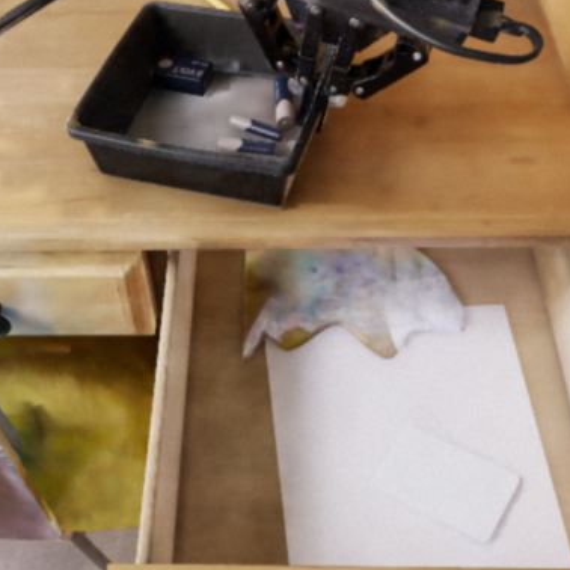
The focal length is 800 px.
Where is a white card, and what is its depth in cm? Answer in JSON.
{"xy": [484, 498], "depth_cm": 60.3}
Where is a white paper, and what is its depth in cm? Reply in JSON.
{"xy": [474, 398], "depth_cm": 65.8}
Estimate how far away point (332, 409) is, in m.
0.66
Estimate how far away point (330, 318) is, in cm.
70.3
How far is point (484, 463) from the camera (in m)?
0.62
